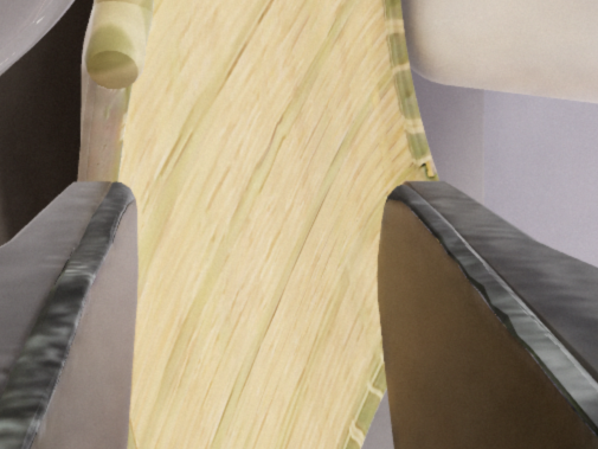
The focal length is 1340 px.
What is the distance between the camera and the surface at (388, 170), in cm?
~41 cm
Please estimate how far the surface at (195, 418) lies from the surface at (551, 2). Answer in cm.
~18 cm
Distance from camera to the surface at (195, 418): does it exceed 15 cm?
yes
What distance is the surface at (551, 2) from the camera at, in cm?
~38 cm
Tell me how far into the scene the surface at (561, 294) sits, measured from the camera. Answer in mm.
~90 mm
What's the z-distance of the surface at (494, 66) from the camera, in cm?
~40 cm
